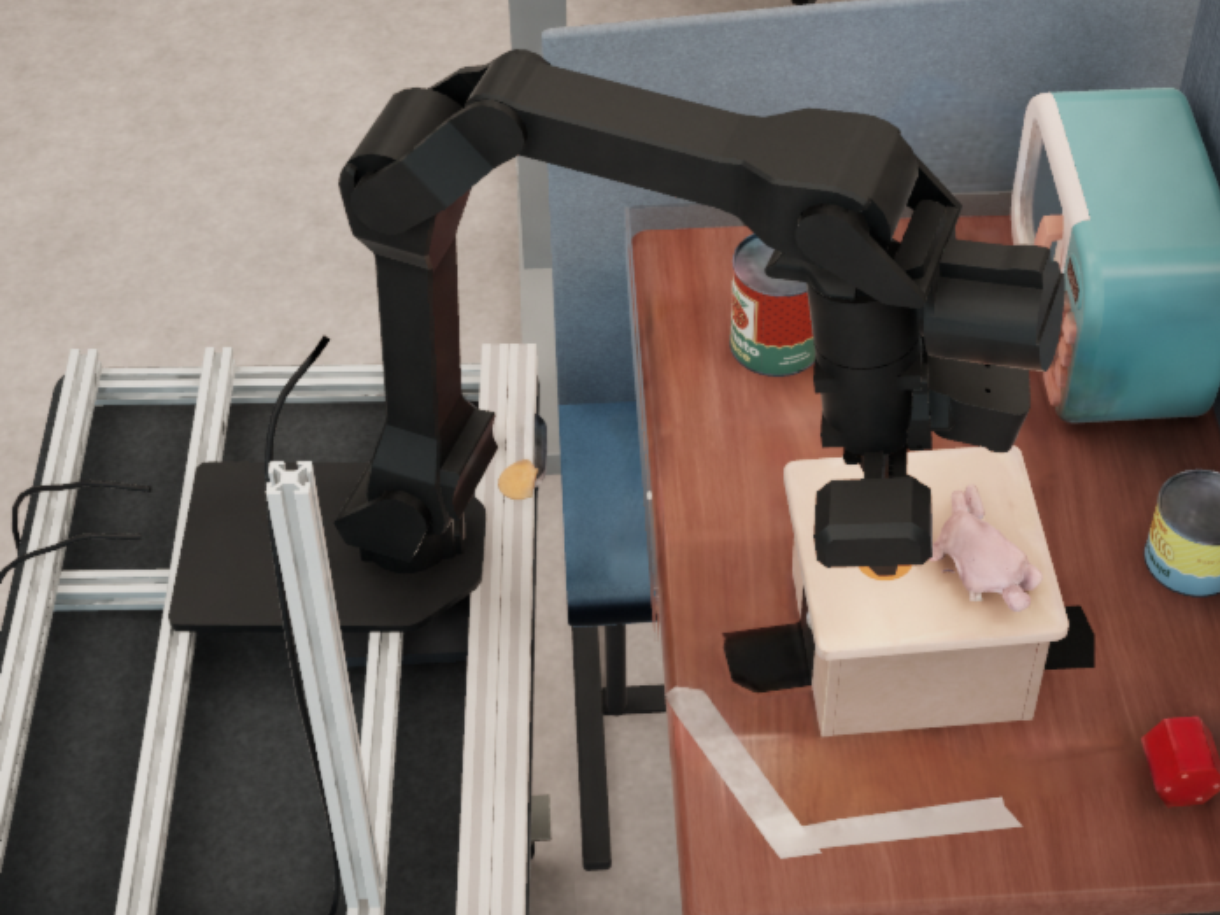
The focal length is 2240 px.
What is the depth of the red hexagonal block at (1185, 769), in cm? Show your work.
Real size ≈ 5.5 cm
Edges: (1171, 719), (1196, 804)
Apparent size = √((1196 − 1171)² + (804 − 719)²) = 89 px
Depth = focal length × real size / apparent size = 2240 × 5.5 / 89 = 138.4 cm
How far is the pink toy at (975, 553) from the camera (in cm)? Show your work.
Real size ≈ 7.5 cm
Edges: (948, 517), (1019, 611)
Apparent size = √((1019 − 948)² + (611 − 517)²) = 118 px
Depth = focal length × real size / apparent size = 2240 × 7.5 / 118 = 142.4 cm
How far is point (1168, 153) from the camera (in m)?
1.55
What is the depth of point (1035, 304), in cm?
112.0
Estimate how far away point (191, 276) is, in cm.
265.2
